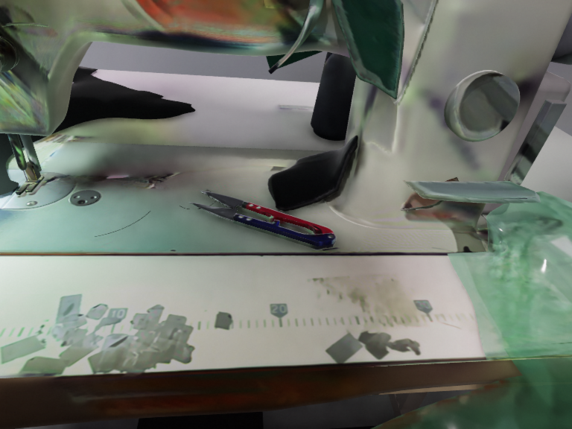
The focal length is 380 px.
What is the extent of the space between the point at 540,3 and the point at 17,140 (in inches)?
15.24

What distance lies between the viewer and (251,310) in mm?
244

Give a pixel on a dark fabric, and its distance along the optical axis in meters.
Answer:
[113, 103], 0.480 meters

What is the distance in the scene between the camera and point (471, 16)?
240 mm

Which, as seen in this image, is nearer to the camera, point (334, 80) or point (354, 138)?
point (354, 138)

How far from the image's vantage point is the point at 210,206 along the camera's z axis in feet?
1.065

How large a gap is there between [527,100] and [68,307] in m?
0.343

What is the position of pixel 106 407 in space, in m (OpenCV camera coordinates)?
(-0.098, 0.106, 0.206)

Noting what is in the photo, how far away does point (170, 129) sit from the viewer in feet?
1.489

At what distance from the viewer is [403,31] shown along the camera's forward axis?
0.218 metres

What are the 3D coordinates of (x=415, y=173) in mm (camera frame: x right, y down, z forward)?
(104, -33, 302)

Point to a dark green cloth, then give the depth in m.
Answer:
(364,37), 0.219 m

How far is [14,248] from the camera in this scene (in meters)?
0.269

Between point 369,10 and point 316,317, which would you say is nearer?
point 369,10

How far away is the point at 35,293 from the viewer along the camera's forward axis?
0.786 feet

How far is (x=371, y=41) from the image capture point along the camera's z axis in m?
0.218

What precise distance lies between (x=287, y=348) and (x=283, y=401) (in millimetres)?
30

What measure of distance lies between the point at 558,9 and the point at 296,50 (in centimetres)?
16.9

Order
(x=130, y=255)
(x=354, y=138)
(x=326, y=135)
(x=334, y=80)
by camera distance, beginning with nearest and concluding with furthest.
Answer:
(x=130, y=255)
(x=354, y=138)
(x=334, y=80)
(x=326, y=135)
